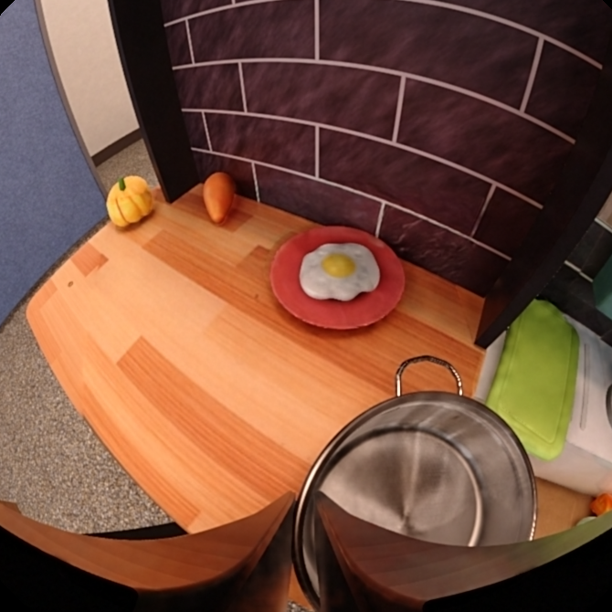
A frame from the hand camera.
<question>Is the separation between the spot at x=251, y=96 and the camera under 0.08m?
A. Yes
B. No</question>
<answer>B</answer>
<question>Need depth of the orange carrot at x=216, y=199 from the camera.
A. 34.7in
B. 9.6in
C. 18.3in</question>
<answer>B</answer>
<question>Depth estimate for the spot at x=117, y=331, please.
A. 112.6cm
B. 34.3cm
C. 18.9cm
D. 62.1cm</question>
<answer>C</answer>
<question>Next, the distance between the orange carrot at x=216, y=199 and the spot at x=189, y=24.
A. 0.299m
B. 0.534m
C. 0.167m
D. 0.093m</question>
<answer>C</answer>
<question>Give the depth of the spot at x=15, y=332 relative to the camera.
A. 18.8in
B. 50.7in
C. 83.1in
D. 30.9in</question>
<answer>D</answer>
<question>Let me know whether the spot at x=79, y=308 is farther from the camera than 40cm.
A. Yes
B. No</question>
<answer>B</answer>
